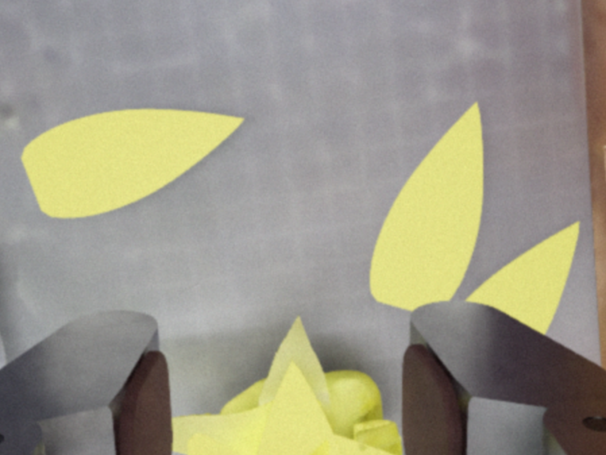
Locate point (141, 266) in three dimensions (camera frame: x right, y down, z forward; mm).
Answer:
(-45, 11, 256)

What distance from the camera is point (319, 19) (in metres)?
0.239

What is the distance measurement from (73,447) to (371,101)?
0.124 metres

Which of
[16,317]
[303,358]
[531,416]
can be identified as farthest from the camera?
[16,317]

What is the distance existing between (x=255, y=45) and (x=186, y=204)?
0.153ft

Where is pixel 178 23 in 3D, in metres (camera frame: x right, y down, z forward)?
(-0.032, -0.052, 0.238)

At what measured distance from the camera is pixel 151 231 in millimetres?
254

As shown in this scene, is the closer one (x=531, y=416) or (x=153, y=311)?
(x=531, y=416)

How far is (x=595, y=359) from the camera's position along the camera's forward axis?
269 millimetres

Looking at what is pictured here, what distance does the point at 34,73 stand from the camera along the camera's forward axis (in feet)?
0.788

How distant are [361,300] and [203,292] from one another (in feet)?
0.145

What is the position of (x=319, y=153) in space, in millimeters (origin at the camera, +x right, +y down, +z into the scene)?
(4, -20, 249)

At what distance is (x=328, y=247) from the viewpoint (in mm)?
257

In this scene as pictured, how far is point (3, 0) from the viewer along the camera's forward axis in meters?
0.235

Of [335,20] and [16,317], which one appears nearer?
[335,20]

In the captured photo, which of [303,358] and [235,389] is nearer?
[303,358]

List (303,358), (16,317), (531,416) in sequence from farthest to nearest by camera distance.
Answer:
(16,317), (303,358), (531,416)

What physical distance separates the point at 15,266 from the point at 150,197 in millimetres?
43

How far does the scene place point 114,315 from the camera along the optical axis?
20.6 cm

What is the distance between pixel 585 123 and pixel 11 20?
15.2 centimetres

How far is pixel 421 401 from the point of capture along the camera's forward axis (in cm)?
18.7

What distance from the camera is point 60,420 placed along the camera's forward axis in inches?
6.35

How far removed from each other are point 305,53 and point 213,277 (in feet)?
0.217
